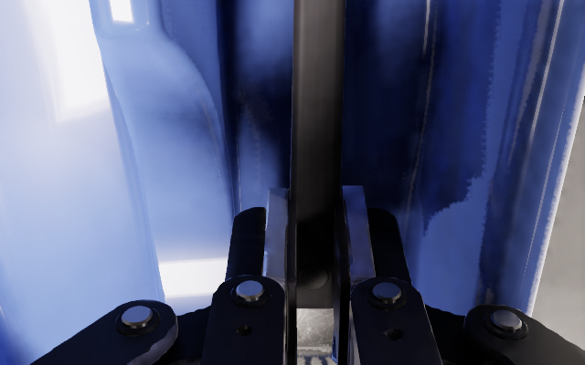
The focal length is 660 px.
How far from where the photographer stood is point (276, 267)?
0.120 meters

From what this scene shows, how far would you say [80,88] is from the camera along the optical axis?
15.1 cm

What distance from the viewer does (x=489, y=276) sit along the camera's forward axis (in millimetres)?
123

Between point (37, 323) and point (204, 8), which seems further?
point (37, 323)

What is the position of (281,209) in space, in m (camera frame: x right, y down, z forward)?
(-0.002, 0.006, 0.138)

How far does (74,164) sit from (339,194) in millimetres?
67

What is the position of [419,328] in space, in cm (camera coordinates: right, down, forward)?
(2.0, 2.3, 10.4)

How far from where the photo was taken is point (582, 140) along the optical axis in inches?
6.31

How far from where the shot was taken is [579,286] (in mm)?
183

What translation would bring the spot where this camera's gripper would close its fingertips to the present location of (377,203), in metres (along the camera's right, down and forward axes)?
(0.017, -0.004, 0.014)

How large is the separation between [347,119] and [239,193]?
33mm

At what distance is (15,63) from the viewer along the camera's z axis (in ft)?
0.486

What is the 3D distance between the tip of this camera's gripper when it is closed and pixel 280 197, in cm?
1.5

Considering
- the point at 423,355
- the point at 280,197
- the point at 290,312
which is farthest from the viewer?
the point at 280,197

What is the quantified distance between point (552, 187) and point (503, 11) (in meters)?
0.031

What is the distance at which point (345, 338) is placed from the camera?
0.123 metres

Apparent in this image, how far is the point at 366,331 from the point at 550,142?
0.043 m

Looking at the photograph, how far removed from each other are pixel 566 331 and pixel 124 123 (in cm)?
13.7

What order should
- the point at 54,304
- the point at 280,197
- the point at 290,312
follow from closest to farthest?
the point at 290,312
the point at 280,197
the point at 54,304

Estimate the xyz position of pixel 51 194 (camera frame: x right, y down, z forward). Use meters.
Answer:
(-0.061, 0.003, 0.165)

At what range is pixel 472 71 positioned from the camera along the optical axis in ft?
0.402

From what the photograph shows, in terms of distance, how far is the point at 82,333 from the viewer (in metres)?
0.103

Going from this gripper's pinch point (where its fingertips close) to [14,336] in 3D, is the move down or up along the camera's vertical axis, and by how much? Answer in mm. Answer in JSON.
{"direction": "down", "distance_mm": 34}

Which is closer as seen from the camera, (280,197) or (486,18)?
(486,18)

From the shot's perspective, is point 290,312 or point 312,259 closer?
point 290,312

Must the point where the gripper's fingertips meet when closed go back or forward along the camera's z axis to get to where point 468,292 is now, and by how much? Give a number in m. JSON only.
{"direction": "back", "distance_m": 0.022}

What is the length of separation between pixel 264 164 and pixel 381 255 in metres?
0.044
